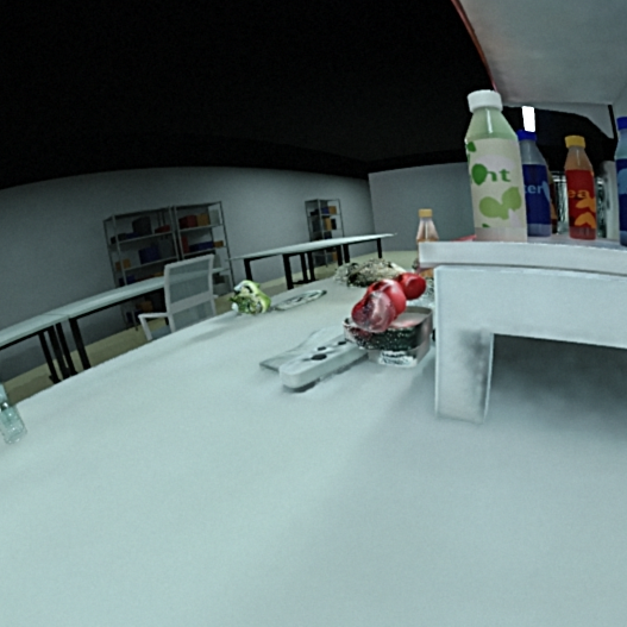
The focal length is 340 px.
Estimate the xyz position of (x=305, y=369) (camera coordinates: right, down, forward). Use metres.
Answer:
(-0.010, 0.069, 0.420)

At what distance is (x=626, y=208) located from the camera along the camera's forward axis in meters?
0.35

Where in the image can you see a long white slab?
(298, 376)

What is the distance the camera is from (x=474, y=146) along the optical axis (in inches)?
12.90

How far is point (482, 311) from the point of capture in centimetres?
27.1

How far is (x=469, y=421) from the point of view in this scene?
30.1 centimetres

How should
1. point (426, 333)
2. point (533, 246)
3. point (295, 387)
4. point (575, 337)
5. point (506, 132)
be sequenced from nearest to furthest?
point (575, 337) < point (533, 246) < point (506, 132) < point (295, 387) < point (426, 333)

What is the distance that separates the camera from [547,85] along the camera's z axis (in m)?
0.53

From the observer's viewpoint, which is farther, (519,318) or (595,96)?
(595,96)

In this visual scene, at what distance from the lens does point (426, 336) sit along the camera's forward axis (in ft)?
1.58

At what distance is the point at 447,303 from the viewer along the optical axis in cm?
28.9

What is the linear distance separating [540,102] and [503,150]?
2.055 feet

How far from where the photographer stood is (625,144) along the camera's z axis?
0.33 metres

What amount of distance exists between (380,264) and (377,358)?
0.62 m

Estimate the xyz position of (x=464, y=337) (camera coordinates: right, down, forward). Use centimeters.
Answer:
(13.5, 1.9, 28.7)

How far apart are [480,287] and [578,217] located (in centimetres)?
45.2

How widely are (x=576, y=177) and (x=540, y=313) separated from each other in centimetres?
46.2

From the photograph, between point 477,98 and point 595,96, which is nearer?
point 477,98
